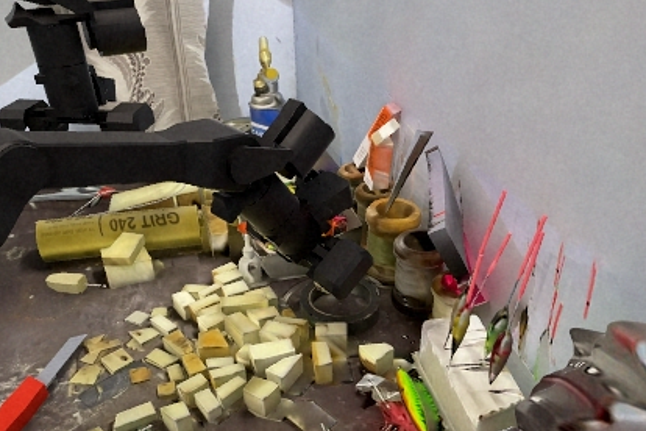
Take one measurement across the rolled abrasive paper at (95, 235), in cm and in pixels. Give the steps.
Real span ≈ 23.4 cm
Edge pixels: (37, 242), (199, 223)
Span in pixels = √((199 - 37)² + (242 - 223)²) = 163 px
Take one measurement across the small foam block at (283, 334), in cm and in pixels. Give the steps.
Real span ≈ 4.9 cm
Edge pixels: (260, 330), (299, 338)
Span in pixels = √((299 - 260)² + (338 - 330)²) = 40 px
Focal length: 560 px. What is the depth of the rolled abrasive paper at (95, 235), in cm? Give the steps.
Depth = focal length × real span / span in pixels = 560 × 23.4 / 163 = 80.4 cm
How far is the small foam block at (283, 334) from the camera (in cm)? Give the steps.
Depth = focal length × real span / span in pixels = 560 × 4.9 / 40 = 68.6 cm
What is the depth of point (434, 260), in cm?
72.0
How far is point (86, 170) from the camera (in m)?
0.436
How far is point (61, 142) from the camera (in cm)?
41.6
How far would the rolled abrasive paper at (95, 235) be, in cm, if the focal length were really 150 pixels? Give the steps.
Depth = focal length × real span / span in pixels = 150 × 23.4 / 163 = 21.5 cm
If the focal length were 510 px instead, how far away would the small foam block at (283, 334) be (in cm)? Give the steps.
Depth = focal length × real span / span in pixels = 510 × 4.9 / 40 = 62.5 cm
